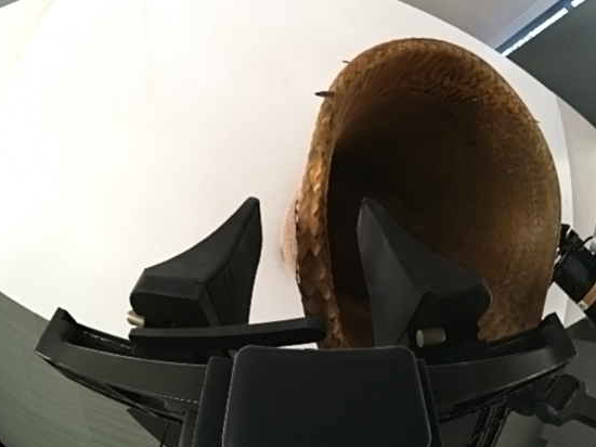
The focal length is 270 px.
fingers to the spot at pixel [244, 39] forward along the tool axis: 35.7 centimetres
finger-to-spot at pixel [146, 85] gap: 37.3 centimetres
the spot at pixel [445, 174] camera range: 27.8 centimetres
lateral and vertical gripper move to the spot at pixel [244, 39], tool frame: 10.4 centimetres left, 7.9 centimetres up
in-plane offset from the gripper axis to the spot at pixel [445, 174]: 15.7 centimetres right, 5.8 centimetres down
